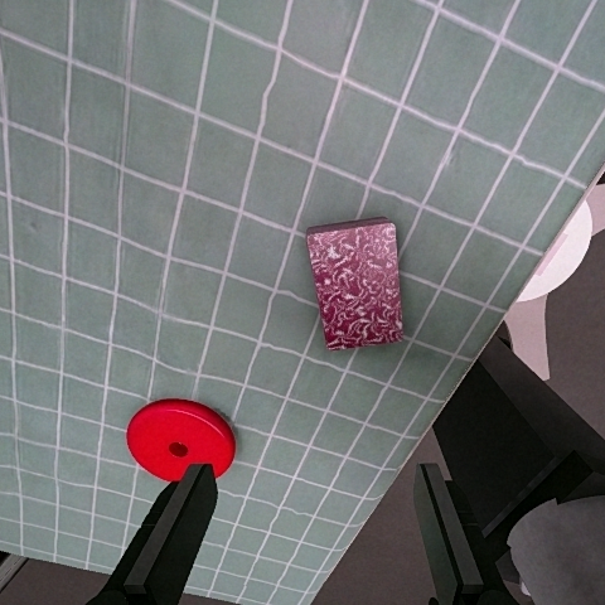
end effector tip to the red round disc at pixel [160, 417] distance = 7.9 in.
end effector tip to the spot at [445, 110] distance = 8.2 in.
end effector tip to the spot at [230, 271] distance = 6.1 in.
end effector tip to the spot at [156, 425] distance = 8.2 in.
